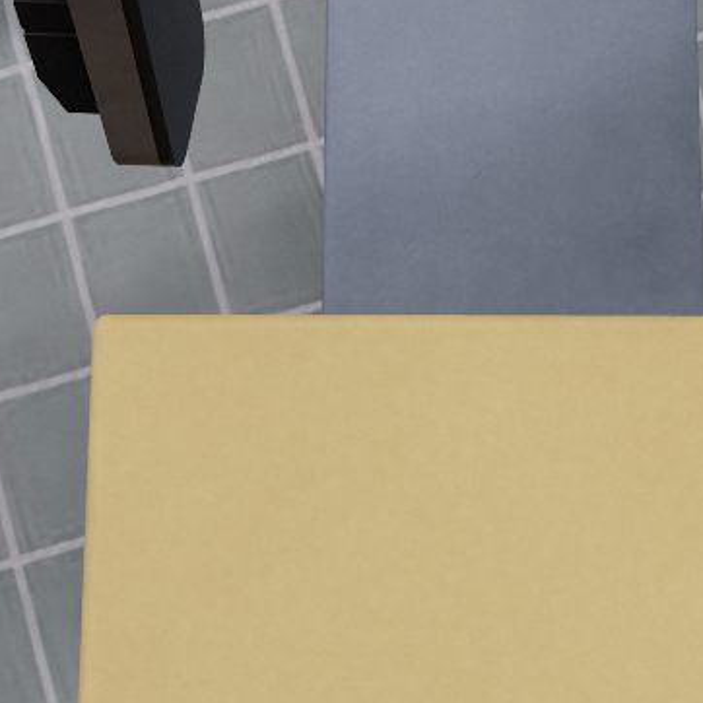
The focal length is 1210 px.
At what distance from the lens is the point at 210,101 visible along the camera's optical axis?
0.373 metres

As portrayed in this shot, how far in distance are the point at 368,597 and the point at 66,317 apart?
291 millimetres

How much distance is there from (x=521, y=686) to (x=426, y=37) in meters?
0.161

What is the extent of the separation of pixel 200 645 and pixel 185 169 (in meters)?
0.293

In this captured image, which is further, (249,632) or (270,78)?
(270,78)

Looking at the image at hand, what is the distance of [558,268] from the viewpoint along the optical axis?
0.220 meters

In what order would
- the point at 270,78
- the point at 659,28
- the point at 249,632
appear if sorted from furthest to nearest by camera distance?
the point at 270,78 → the point at 659,28 → the point at 249,632

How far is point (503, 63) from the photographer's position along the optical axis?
22.5cm

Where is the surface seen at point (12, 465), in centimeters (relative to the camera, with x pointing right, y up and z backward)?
(-9.9, -3.3, -36.5)

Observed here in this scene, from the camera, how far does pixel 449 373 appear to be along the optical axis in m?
0.092

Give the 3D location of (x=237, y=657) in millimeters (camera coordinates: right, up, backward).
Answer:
(-8, -23, -91)

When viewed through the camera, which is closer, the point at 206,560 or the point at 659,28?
the point at 206,560

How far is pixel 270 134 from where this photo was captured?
1.218 ft

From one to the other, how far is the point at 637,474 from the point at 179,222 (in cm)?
29.2

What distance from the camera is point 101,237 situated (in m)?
0.371

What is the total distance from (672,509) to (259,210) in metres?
0.289

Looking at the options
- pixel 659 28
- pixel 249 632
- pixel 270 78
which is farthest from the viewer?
pixel 270 78

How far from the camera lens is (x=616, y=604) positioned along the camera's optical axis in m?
0.090

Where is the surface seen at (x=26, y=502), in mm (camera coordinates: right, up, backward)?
(-95, -44, -364)

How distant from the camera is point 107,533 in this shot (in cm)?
9.3

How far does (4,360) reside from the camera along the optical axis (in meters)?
0.368

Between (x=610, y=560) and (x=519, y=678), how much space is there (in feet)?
0.036
